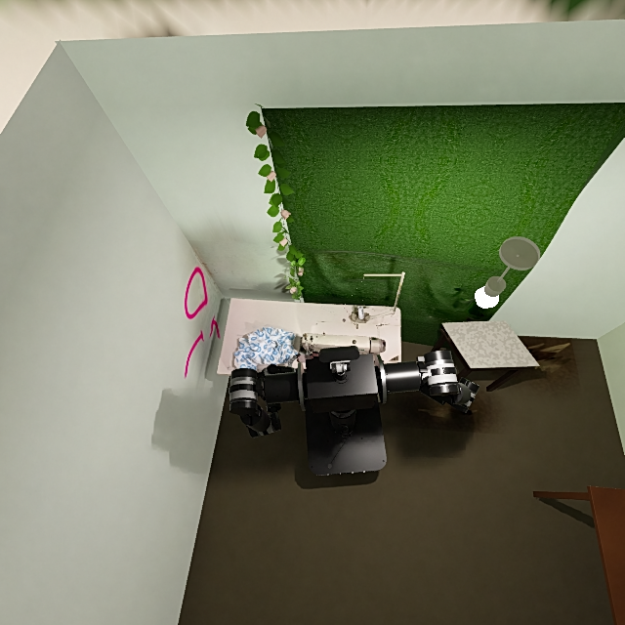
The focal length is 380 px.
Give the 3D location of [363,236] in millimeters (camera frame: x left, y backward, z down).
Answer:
(-283, -2084, -417)

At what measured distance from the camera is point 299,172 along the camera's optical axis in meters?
1.73

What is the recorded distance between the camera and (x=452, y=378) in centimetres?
163.7

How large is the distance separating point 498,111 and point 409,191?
1.547 feet

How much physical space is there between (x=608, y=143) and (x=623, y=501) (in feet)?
6.03

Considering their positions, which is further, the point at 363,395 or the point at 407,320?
the point at 407,320

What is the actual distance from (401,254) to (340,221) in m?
0.43

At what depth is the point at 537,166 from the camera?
1558 mm

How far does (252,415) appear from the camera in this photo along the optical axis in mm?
1772

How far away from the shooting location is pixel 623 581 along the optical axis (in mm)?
1883

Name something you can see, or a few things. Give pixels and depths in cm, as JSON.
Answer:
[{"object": "blue-patterned white fabric", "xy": [279, 340], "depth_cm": 257.4}]

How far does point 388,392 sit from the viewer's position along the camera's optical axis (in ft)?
5.40

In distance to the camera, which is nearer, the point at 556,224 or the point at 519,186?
the point at 519,186

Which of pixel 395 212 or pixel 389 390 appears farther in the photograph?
pixel 395 212

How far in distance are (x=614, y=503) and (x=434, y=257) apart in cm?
163.1

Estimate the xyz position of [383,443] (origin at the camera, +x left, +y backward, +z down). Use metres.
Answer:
(-0.485, -2.589, 0.900)

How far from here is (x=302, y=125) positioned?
4.926 feet

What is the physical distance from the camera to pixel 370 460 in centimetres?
255.1
